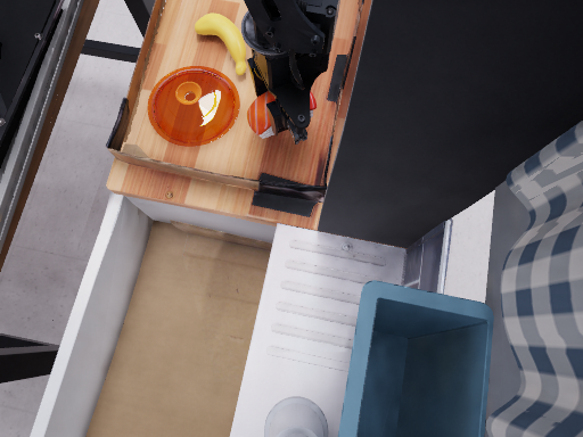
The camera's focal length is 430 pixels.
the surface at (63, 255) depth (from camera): 90.9 cm
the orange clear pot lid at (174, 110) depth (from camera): 39.0 cm
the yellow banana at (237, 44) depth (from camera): 40.8 cm
